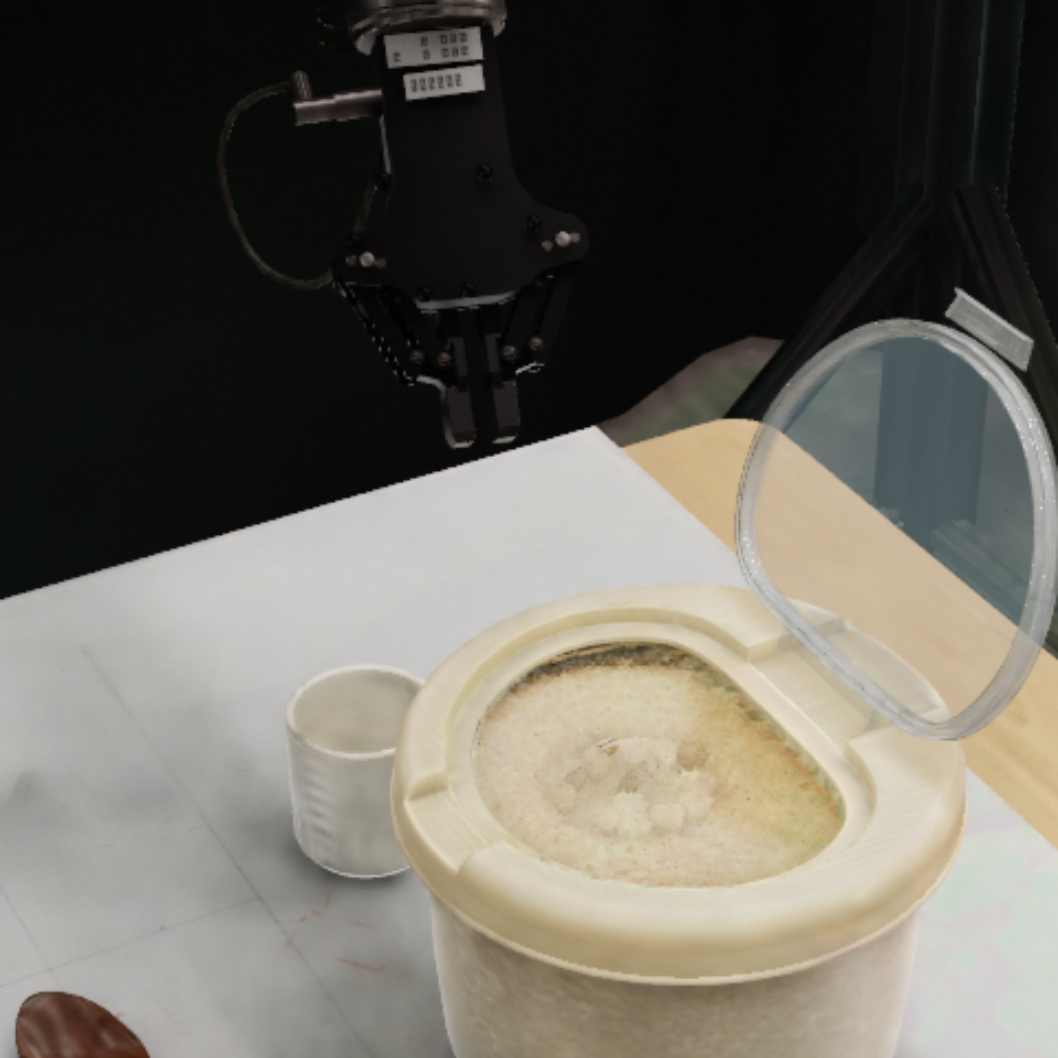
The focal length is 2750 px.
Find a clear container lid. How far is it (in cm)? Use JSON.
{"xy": [856, 618], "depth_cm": 97.8}
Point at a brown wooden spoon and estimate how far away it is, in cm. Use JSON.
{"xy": [87, 1041], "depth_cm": 104.9}
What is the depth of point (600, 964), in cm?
89.8
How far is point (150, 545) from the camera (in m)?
2.437
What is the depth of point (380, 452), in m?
2.494
